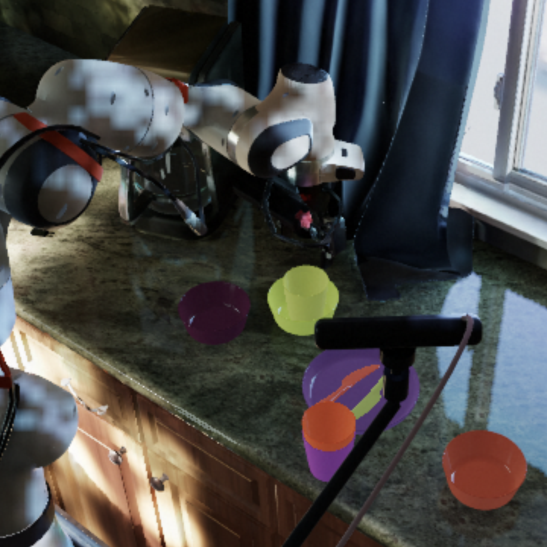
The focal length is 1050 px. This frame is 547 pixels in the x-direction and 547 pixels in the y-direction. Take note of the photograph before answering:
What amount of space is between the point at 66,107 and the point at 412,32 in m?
0.739

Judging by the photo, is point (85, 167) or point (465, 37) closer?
point (85, 167)

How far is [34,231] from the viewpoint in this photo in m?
1.988

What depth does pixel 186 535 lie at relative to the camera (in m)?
2.009

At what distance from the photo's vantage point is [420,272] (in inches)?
73.54

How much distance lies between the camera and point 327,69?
1860mm

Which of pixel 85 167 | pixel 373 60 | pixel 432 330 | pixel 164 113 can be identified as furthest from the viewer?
pixel 373 60

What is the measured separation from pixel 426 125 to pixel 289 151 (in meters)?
0.351

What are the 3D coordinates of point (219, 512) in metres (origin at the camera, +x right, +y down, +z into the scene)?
(-0.090, 0.405, 1.832)

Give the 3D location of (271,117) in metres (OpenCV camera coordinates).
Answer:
(-0.004, -0.215, 1.442)

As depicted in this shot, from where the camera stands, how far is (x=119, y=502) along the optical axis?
2.112 metres

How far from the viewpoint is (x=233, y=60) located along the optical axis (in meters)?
1.867

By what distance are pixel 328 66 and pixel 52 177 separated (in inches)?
33.22

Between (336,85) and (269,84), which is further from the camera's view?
(269,84)

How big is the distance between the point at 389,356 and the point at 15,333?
1.052m

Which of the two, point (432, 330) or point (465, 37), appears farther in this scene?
point (465, 37)

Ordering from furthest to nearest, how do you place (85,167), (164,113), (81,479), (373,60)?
(81,479) → (373,60) → (164,113) → (85,167)

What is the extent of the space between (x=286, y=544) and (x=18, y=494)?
1.466 feet

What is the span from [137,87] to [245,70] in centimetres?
80.5

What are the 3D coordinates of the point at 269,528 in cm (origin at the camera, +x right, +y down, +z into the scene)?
(-0.5, 41.4, 175.5)

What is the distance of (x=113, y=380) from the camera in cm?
181.2

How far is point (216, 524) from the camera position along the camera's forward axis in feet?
6.144

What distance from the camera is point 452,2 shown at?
157.6cm
